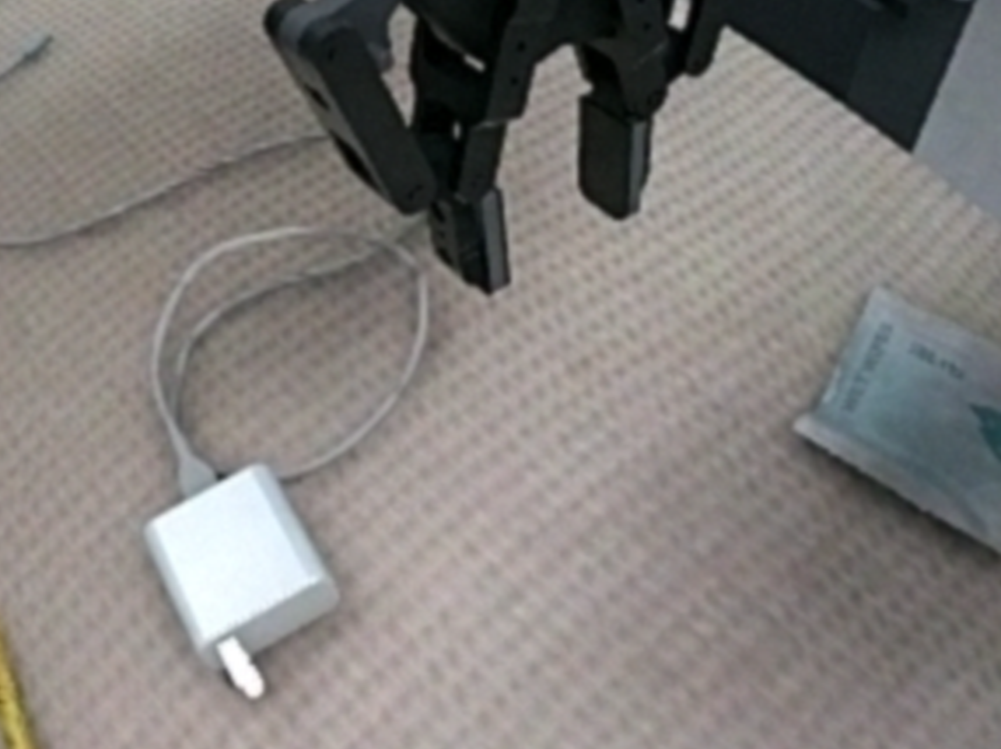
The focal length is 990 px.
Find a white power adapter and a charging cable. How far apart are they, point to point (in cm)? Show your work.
White power adapter: pixel (253, 593), depth ≈ 30.4 cm
Charging cable: pixel (383, 243), depth ≈ 36.2 cm
Difference across the image ≈ 13.3 cm
Depth difference = 36.2 − 30.4 = 5.8 cm
Distance = √(difference across the image² + depth difference²) = √(13.3² + 5.8²) = 14.5 cm
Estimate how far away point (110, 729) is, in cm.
30.8
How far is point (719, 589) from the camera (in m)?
0.347
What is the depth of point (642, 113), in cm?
25.9
